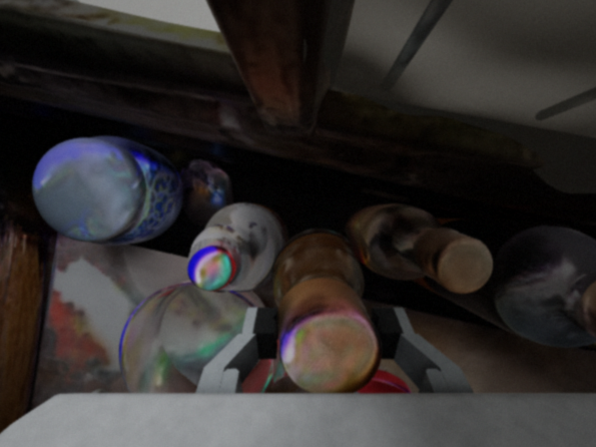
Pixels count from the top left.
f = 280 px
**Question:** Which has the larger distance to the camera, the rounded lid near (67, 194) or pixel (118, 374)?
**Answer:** Pixel (118, 374)

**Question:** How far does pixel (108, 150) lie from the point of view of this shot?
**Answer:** 27 cm

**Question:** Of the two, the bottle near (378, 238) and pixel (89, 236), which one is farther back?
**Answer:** Pixel (89, 236)

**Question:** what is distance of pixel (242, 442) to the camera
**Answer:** 8 cm

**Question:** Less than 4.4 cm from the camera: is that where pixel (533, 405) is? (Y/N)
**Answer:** N

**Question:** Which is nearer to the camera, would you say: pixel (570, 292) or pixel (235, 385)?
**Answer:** Pixel (235, 385)

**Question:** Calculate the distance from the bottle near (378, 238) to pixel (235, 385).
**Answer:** 17 cm

